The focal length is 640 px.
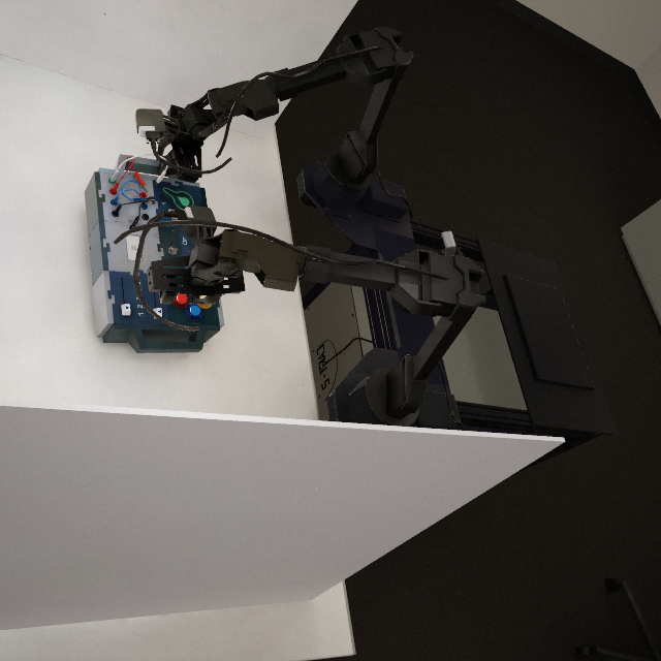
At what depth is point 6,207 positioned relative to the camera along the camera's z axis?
1.203m

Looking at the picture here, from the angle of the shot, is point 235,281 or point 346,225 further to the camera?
point 346,225

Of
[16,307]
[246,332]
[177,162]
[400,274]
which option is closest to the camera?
[400,274]

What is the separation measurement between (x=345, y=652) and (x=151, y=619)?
1.151 ft

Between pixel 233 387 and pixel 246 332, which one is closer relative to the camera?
pixel 233 387

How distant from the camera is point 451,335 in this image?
101.6cm

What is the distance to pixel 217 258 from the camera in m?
0.928

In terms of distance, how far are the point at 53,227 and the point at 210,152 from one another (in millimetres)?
468

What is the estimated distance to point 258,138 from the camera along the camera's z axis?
66.11 inches

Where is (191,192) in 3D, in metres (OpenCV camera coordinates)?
(-0.280, -0.277, 1.295)

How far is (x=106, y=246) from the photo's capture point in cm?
115.5

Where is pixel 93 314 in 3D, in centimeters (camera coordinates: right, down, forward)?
(-43.8, -3.0, 118.8)

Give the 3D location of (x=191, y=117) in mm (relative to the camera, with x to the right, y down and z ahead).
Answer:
(-248, -381, 1148)

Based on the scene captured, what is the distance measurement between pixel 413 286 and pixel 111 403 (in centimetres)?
57.5

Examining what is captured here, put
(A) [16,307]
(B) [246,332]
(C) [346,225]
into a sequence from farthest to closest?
(C) [346,225]
(B) [246,332]
(A) [16,307]

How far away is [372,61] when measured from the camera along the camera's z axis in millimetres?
1175

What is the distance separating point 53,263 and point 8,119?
1.145 feet

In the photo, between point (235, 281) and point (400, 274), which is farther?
point (235, 281)

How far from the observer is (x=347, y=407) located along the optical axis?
125.2 cm

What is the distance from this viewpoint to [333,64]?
1.174 meters

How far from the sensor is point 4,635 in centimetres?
88.3

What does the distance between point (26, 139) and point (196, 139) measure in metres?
0.385

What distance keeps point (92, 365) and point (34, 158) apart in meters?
0.465
